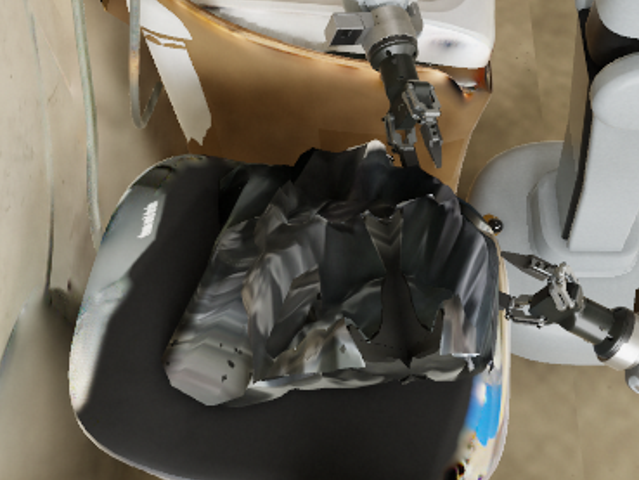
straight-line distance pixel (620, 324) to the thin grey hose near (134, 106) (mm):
842
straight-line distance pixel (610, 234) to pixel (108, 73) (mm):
1061
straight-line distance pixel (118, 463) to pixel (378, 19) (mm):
966
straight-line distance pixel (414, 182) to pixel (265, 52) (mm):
361
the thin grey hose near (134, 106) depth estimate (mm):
1200
